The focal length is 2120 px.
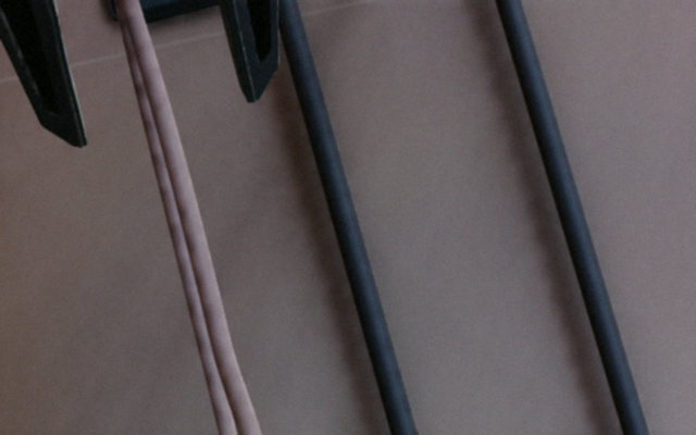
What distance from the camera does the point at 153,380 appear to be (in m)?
1.419

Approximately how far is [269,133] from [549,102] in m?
0.193

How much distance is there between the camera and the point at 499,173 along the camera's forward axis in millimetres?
1463

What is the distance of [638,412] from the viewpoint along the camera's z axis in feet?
4.601

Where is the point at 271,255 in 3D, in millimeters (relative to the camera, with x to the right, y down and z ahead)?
(-52, 25, 1441)

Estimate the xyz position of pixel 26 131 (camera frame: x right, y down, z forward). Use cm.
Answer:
(-21.9, -5.9, 144.3)

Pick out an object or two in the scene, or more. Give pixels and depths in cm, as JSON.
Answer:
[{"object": "clothes rack", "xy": [572, 207], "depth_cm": 142.4}, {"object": "wire hanger", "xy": [146, 67], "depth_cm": 40.2}]

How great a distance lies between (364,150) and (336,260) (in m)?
0.079

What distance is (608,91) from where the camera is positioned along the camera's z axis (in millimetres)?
1480

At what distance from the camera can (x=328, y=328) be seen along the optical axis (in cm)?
143.4

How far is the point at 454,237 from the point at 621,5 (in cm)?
20.6

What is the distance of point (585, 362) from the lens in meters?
1.443

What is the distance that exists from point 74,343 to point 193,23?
0.236 m

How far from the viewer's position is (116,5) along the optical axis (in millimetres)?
451

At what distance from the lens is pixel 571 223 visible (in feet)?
4.668
